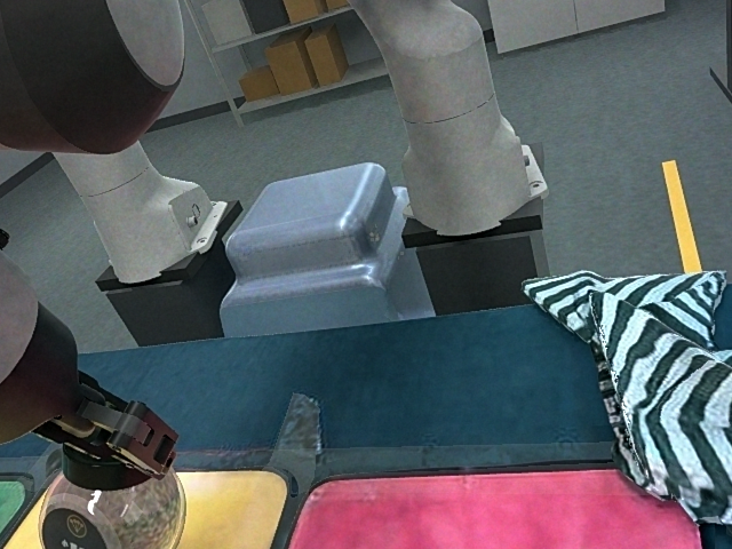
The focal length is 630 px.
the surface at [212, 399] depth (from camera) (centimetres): 66.9
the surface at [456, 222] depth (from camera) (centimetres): 76.0
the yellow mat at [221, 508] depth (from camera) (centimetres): 53.4
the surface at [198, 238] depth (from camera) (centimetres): 98.0
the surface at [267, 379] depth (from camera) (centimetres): 66.9
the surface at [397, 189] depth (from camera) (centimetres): 106.6
